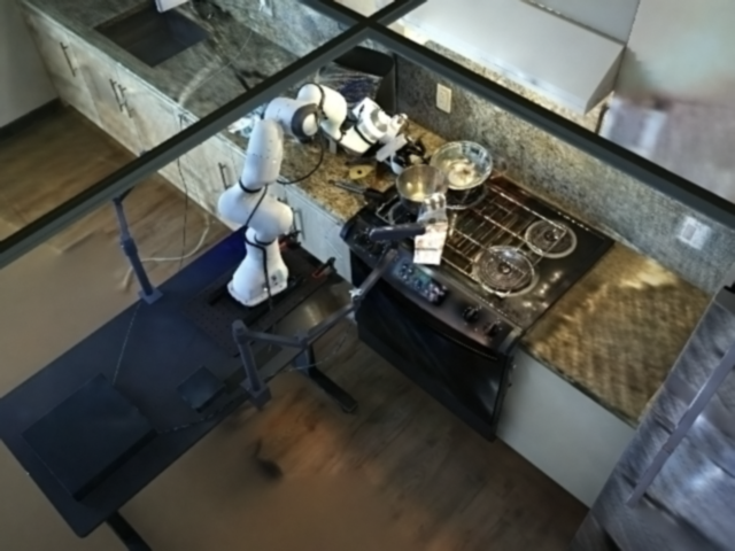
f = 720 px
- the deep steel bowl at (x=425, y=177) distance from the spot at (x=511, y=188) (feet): 1
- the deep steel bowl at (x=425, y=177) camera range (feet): 9
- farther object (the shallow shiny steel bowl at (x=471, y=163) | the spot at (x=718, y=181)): shallow shiny steel bowl at (x=471, y=163)
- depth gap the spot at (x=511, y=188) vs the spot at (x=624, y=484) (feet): 2
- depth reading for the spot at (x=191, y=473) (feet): 10
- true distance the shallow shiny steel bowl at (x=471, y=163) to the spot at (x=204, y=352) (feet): 4
